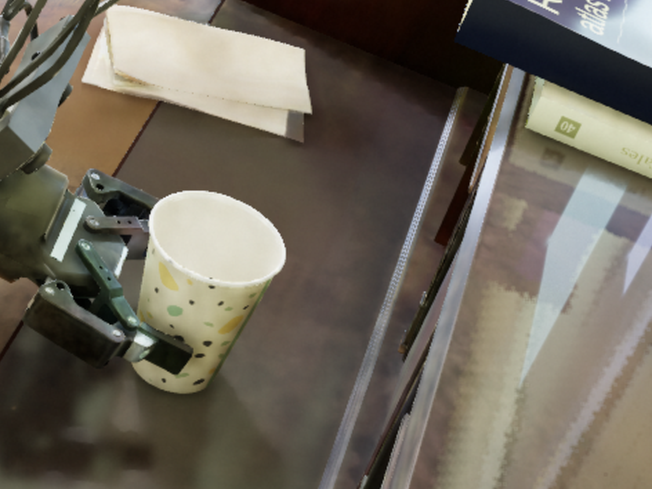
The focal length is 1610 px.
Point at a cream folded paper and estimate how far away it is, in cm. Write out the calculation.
Location: (227, 84)
Opposite edges: (96, 39), (309, 97)
Size in pixels = √((309 − 96)² + (97 − 39)²) = 221 px
True size ≈ 18.2 cm
Depth = focal length × true size / size in pixels = 1610 × 18.2 / 221 = 132.6 cm
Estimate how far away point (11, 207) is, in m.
0.968
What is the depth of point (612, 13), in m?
0.912
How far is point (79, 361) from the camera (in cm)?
104.7
